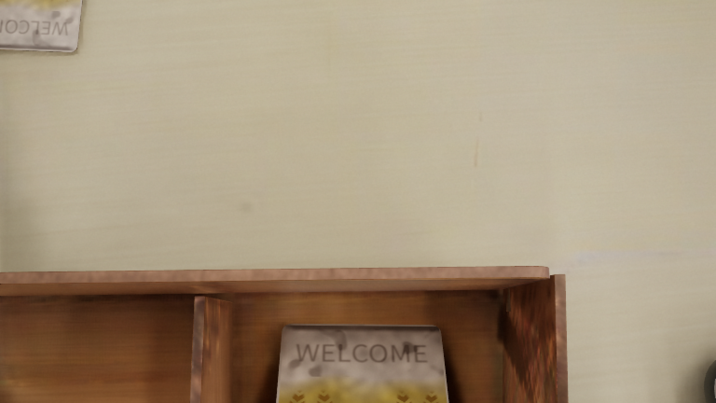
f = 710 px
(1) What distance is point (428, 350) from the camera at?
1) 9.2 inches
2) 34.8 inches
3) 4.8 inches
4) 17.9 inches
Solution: 1) 9.2 inches
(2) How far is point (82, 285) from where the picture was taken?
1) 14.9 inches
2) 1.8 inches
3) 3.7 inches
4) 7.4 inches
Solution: 4) 7.4 inches
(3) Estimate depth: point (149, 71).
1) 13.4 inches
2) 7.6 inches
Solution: 1) 13.4 inches
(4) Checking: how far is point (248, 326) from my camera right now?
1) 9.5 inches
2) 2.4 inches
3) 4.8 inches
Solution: 1) 9.5 inches
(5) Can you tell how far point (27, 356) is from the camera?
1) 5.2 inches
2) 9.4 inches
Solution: 2) 9.4 inches
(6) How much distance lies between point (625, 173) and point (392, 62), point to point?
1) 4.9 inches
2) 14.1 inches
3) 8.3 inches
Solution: 1) 4.9 inches
